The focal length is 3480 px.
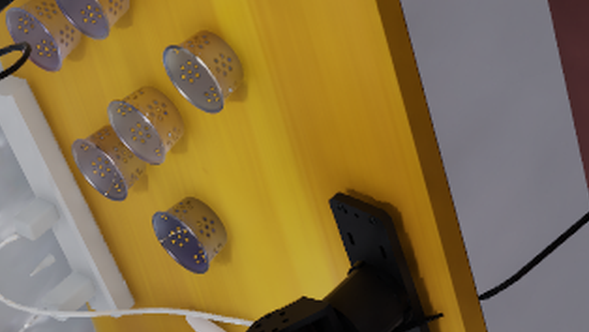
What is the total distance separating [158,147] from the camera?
3.26 meters

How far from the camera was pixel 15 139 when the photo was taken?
344.8cm

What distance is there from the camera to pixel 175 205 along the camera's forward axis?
330.8cm

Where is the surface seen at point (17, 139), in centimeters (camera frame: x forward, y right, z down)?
(344.5, -27.4, -2.6)

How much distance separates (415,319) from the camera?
10.157ft

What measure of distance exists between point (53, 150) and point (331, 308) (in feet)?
1.65

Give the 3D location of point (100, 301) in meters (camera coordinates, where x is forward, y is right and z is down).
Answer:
(3.547, -0.198, 0.138)

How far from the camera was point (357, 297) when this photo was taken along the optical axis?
3064mm

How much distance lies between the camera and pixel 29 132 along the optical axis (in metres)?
3.42

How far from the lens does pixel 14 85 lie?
3.41m

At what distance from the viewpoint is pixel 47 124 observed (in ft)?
11.28
